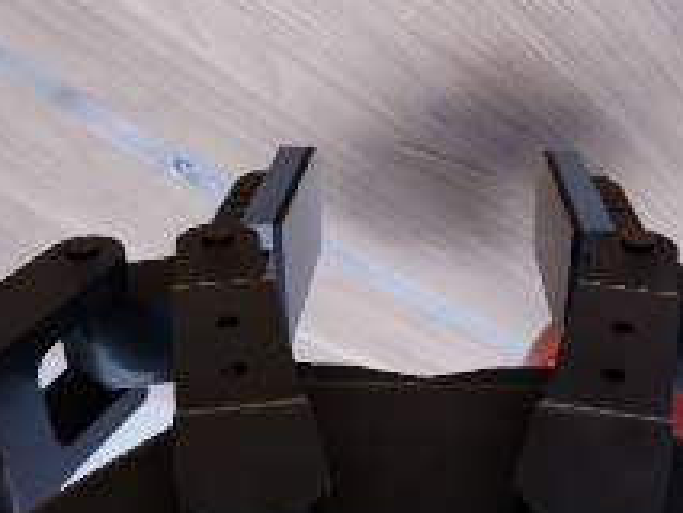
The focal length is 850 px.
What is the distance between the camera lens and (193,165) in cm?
51.2

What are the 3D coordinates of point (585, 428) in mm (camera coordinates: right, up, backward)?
(20, -15, -68)

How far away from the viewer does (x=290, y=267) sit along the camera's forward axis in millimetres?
133

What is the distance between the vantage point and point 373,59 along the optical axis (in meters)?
0.456

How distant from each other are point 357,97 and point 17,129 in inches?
7.92

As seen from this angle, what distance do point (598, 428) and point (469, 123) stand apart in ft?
1.488

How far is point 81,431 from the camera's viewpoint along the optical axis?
111 mm

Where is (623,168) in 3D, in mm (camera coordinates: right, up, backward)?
(195, 59, -563)

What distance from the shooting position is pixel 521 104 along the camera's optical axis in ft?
1.634

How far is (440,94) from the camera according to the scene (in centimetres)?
48.4

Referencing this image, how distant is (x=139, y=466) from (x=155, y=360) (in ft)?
0.135

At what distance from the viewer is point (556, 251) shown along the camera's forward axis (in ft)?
0.444

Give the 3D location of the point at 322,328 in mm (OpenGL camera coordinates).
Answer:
(-16, -59, -692)

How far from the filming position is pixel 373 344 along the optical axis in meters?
0.725

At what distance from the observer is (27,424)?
0.327 ft
